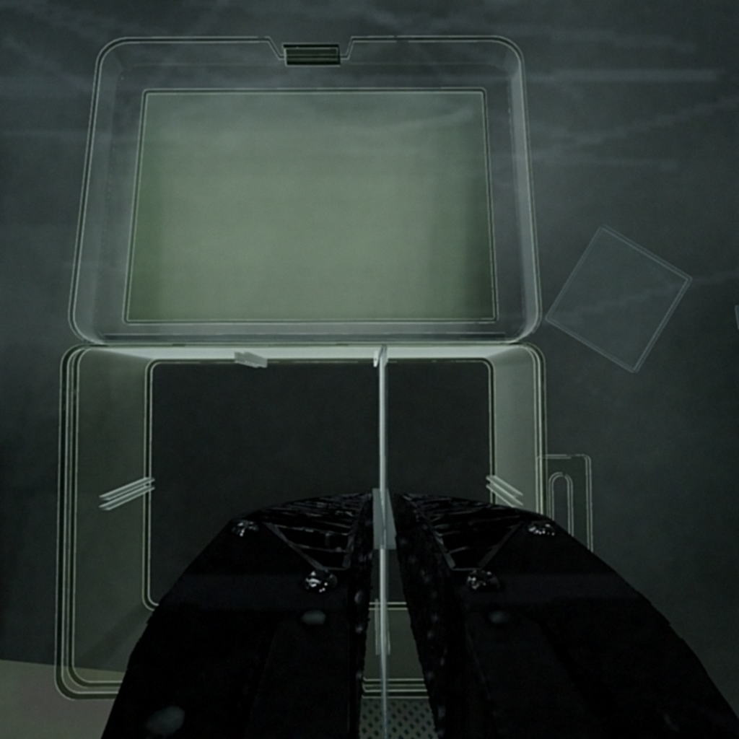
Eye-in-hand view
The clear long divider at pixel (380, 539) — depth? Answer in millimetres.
112 mm
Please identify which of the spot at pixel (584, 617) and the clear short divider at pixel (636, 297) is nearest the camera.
the spot at pixel (584, 617)
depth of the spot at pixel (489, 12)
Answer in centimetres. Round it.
19 cm
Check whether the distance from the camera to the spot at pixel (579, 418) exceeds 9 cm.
yes
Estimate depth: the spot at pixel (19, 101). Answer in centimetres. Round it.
18 cm
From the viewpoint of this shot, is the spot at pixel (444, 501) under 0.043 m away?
no
